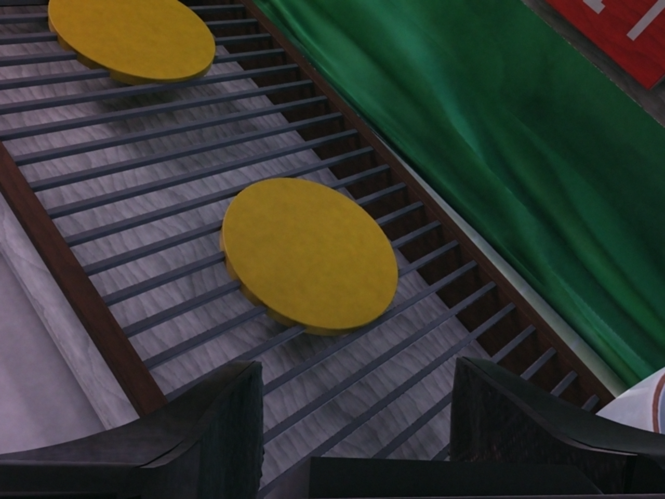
is the camera less than 50 cm away from the point at (105,122)
Yes or no? Answer: Yes.
Find the distance between the point at (245,222) and the camera. Answer: Around 23.1 cm.
How much distance separates the camera from the point at (40,167)? Answer: Around 25.0 cm.
